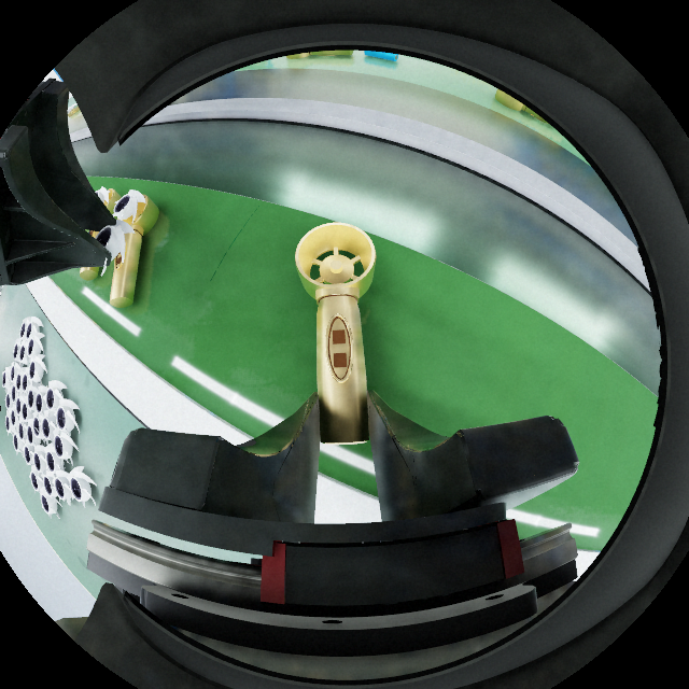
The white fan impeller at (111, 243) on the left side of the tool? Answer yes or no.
Yes.
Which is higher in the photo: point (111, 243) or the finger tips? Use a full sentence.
Point (111, 243) is higher in the photo.
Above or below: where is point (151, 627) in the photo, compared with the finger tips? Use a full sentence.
Point (151, 627) appears below the finger tips in the photo.
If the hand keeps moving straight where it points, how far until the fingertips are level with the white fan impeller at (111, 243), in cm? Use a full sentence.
Projected onto the approach axis, the distance from the fingertips to the white fan impeller at (111, 243) comes to 6.1 cm.
